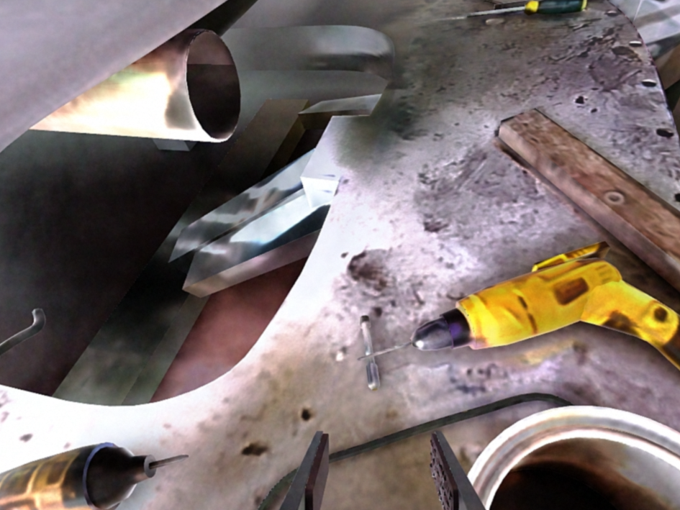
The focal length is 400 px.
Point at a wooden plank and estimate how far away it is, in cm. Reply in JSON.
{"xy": [665, 234], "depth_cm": 45.1}
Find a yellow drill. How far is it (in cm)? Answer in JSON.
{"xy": [643, 316], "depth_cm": 38.2}
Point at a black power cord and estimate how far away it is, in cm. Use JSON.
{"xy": [517, 399], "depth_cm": 38.4}
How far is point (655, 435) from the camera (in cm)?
22.6
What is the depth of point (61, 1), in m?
0.096
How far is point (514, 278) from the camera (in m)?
0.412
